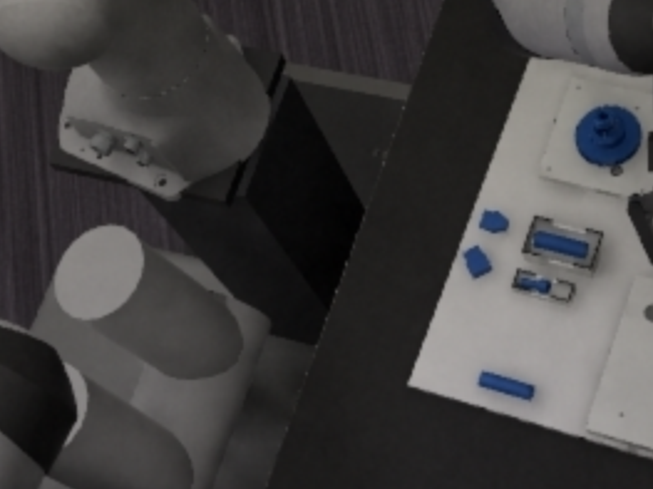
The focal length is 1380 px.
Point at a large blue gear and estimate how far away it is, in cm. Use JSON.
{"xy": [604, 152], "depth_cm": 127.8}
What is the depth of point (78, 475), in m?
1.361
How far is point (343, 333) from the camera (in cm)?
128.8
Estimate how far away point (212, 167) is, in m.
1.358
